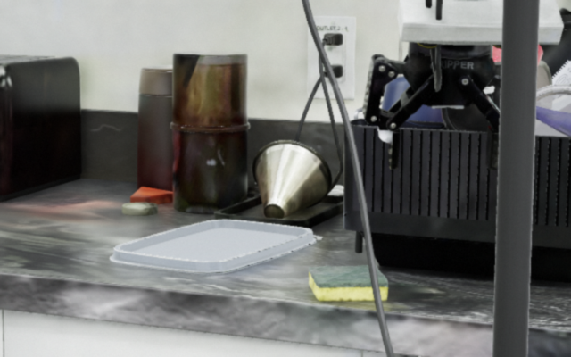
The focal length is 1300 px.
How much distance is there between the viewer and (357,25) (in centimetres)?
182.9

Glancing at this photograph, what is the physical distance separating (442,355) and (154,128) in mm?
742

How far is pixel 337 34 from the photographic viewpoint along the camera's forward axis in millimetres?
1820

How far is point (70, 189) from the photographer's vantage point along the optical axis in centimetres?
188.7

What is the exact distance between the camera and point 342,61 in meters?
1.839

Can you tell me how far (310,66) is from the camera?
185.6cm

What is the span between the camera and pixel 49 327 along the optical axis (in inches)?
53.79

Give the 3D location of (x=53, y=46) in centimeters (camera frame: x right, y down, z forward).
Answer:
(-35.7, -20.2, 199.8)

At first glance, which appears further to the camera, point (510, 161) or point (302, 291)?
point (302, 291)

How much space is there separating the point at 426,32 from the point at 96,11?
989 millimetres

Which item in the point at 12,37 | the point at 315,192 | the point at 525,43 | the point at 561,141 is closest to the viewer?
the point at 525,43

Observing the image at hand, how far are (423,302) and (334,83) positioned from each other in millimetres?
443

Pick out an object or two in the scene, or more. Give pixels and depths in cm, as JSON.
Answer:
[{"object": "dark amber container", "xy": [219, 186], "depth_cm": 169.7}, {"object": "plastic lid", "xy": [251, 245], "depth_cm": 149.3}, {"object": "metal coffee filter", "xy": [284, 170], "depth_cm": 164.8}]

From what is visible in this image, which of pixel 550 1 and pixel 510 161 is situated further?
pixel 550 1

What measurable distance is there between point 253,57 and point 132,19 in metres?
0.202

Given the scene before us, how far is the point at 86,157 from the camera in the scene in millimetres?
1985

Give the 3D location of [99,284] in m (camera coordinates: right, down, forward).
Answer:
(-0.190, 0.108, 1.326)

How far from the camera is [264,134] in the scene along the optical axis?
1.880 m
